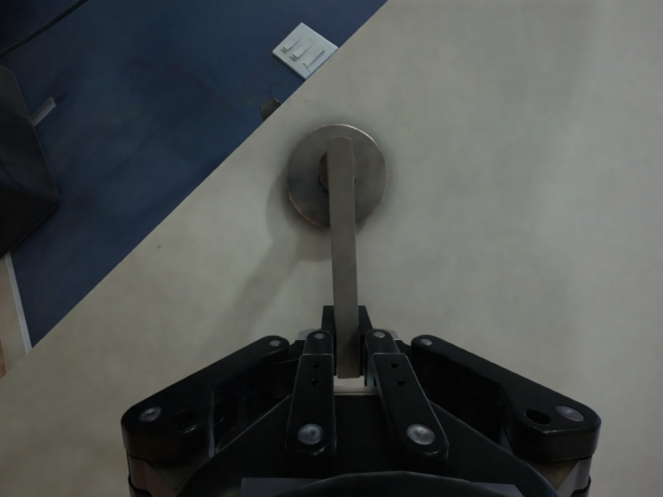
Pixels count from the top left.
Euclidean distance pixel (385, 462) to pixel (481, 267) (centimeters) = 17
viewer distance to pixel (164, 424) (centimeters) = 7
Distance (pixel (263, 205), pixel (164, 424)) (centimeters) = 14
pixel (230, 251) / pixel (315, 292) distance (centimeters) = 7
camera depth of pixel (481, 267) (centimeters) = 20
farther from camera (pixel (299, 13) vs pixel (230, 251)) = pixel (299, 13)
